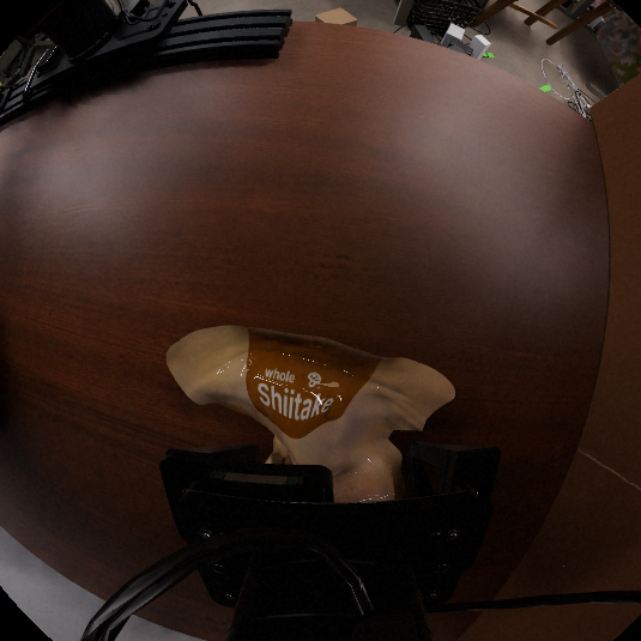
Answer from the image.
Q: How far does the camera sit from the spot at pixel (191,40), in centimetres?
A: The camera is 15.8 centimetres from the spot at pixel (191,40).
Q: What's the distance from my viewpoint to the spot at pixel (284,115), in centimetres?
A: It's about 18.5 centimetres away.
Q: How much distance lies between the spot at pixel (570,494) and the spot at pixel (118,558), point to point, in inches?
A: Best guess: 21.2 inches.
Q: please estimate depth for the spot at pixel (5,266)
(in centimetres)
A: The depth is 19.1 centimetres.
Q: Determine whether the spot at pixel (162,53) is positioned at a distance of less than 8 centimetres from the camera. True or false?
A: false
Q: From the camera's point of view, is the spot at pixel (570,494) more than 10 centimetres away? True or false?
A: true
